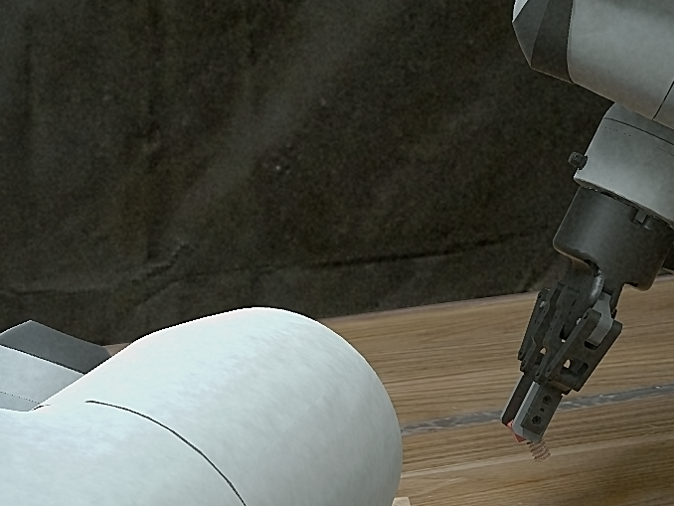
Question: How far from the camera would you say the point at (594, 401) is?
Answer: 1.47 m

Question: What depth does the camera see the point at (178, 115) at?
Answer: 1.58 m

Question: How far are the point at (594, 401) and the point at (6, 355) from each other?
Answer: 0.62 m

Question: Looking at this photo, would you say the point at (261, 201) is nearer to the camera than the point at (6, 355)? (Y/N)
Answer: N

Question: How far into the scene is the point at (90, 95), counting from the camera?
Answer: 1.56 m

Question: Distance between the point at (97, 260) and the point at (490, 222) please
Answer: 0.39 m

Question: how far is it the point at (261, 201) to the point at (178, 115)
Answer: 0.11 m

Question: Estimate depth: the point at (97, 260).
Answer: 1.61 m

